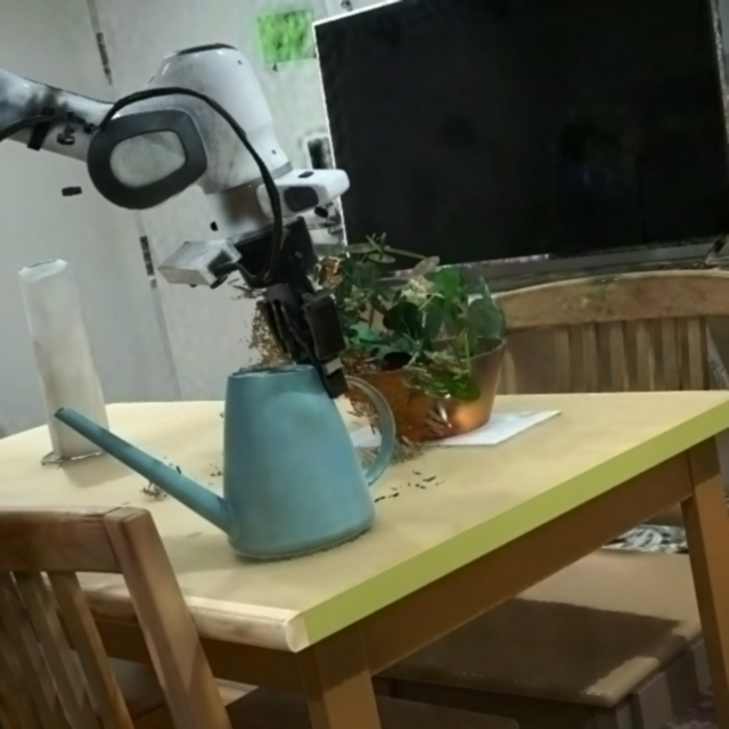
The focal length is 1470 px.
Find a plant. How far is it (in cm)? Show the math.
Position in the image: (464, 366)
Endpoints: (380, 241), (462, 435)
Span in the image = sqrt((462 - 380)^2 + (435 - 241)^2) = 211 px
True span ≈ 25.5 cm
Distance from the camera = focal length * true span / span in the image = 1470 * 25.5 / 211 = 177.7 cm
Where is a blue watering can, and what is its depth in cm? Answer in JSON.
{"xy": [276, 422], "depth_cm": 138.5}
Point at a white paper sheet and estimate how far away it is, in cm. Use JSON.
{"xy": [496, 431], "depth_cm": 175.6}
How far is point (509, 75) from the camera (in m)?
3.175
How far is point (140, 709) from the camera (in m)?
1.955
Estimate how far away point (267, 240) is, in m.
1.382
